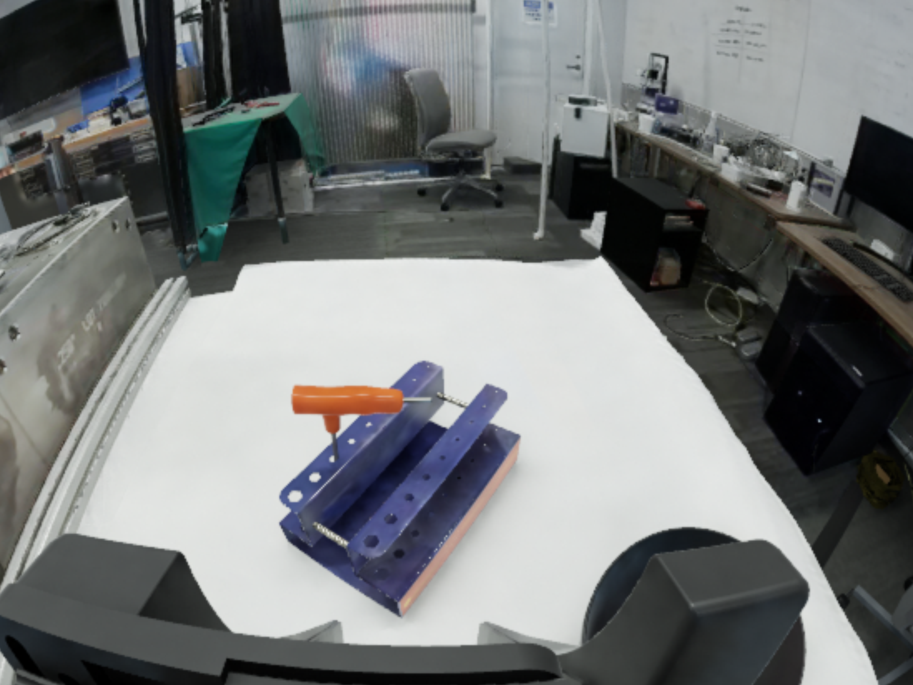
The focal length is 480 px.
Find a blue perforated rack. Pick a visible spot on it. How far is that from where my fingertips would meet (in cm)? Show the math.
Where the fingertips would meet: at (410, 632), depth ≈ 14.5 cm
Blue perforated rack: at (419, 474), depth ≈ 34.2 cm
Forward = object depth - fingertip depth = 34.2 - 14.5 = 19.7 cm
Right of the fingertips ≈ 0.5 cm
Down from the fingertips ≈ -1.6 cm
Distance = sqrt(forward^2 + right^2 + down^2) = sqrt(19.7^2 + 0.5^2 + (-1.6)^2) = 19.8 cm
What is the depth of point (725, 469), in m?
0.388
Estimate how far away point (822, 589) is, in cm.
26.5
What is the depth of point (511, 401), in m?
0.511
